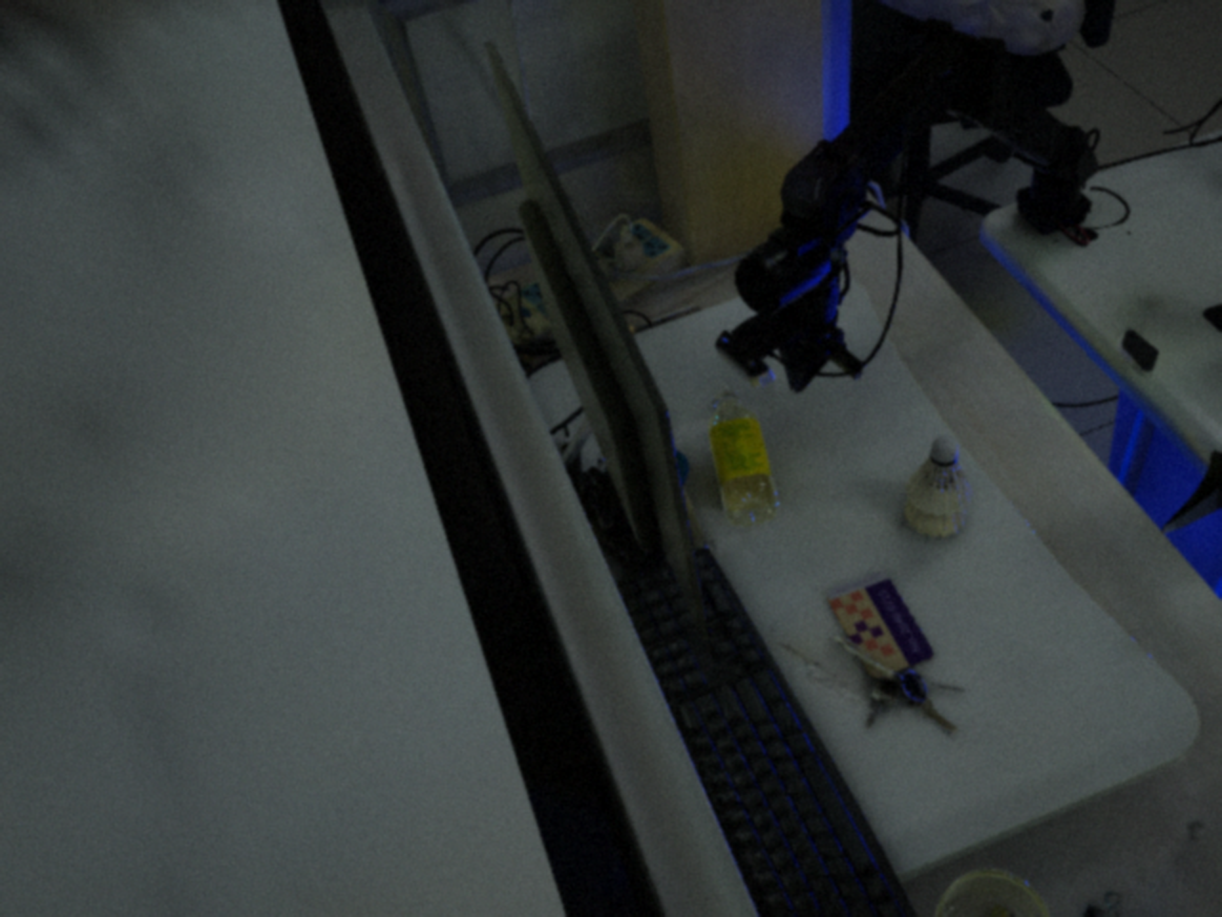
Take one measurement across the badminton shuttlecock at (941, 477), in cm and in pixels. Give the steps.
Actual span ≈ 5.9 cm
Edge pixels: (922, 465), (970, 496)
Apparent span = √((970 − 922)² + (496 − 465)²) = 57 px
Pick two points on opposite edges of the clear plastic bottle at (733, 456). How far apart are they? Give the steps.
Actual span ≈ 5.4 cm
Edge pixels: (714, 461), (765, 449)
Apparent span = √((765 − 714)² + (461 − 449)²) = 52 px
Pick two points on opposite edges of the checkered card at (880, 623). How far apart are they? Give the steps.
Actual span ≈ 6.6 cm
Edge pixels: (851, 641), (907, 607)
Apparent span = √((907 − 851)² + (641 − 607)²) = 66 px
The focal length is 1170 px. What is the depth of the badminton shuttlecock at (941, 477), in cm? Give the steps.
Distance = focal length × actual span ÷ apparent span = 1170 × 5.9 ÷ 57 = 121.1 cm
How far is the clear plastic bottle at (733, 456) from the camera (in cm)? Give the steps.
Distance = focal length × actual span ÷ apparent span = 1170 × 5.4 ÷ 52 = 121.5 cm
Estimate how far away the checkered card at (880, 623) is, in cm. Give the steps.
Distance = focal length × actual span ÷ apparent span = 1170 × 6.6 ÷ 66 = 117.0 cm
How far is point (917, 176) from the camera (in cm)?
256.2
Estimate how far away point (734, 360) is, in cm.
119.6
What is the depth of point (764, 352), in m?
1.183
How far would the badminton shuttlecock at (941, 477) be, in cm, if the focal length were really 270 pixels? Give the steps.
Distance = focal length × actual span ÷ apparent span = 270 × 5.9 ÷ 57 = 27.9 cm
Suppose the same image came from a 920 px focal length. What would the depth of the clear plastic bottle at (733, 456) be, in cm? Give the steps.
Distance = focal length × actual span ÷ apparent span = 920 × 5.4 ÷ 52 = 95.5 cm
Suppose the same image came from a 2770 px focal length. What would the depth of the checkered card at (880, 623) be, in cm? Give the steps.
Distance = focal length × actual span ÷ apparent span = 2770 × 6.6 ÷ 66 = 277.0 cm
